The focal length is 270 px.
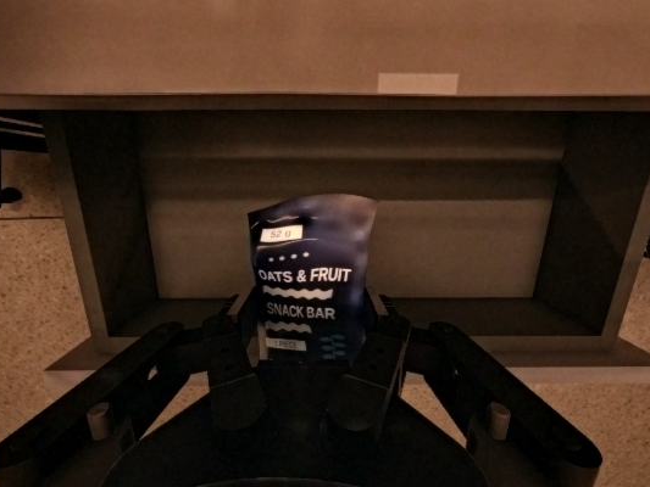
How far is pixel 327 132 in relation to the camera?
12.06 inches

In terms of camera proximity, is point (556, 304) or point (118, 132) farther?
point (556, 304)

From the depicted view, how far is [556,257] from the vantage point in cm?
33.1

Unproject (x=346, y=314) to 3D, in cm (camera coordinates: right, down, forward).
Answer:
(1.2, 4.0, 14.8)

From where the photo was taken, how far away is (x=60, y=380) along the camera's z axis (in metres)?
0.244

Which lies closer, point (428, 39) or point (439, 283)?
point (428, 39)

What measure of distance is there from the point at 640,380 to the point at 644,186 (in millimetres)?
187

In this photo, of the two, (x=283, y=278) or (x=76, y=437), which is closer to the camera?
(x=76, y=437)

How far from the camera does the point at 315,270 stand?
0.469ft

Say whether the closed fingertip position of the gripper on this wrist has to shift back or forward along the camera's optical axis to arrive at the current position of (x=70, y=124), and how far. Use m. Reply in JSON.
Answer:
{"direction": "forward", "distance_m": 0.062}

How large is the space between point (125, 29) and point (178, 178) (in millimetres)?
254

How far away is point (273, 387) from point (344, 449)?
28 millimetres

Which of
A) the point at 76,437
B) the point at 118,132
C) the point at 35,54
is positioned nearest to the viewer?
the point at 76,437

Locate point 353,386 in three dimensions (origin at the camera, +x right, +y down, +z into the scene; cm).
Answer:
(0.7, 3.6, 6.8)

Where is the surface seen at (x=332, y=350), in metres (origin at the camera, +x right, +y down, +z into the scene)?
(0.004, 0.061, 0.153)

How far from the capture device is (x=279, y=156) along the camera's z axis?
31.1cm

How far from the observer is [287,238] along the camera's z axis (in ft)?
0.455

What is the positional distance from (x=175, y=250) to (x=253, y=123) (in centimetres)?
18.6

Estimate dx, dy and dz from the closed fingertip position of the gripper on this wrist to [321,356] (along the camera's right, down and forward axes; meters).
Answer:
(0.007, 0.030, -0.004)

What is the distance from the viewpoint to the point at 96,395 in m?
0.073

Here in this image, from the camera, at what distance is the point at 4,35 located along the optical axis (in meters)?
0.083

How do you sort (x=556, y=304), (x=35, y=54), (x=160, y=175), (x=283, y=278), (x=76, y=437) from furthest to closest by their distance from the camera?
1. (x=556, y=304)
2. (x=160, y=175)
3. (x=283, y=278)
4. (x=35, y=54)
5. (x=76, y=437)

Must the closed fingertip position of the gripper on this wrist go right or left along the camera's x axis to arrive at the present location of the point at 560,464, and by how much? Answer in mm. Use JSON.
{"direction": "right", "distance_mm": 61}

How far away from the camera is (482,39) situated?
89 mm

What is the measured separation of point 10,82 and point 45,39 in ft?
0.064

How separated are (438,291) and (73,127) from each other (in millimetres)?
428

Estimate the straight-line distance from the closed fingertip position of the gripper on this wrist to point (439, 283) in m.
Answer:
0.258
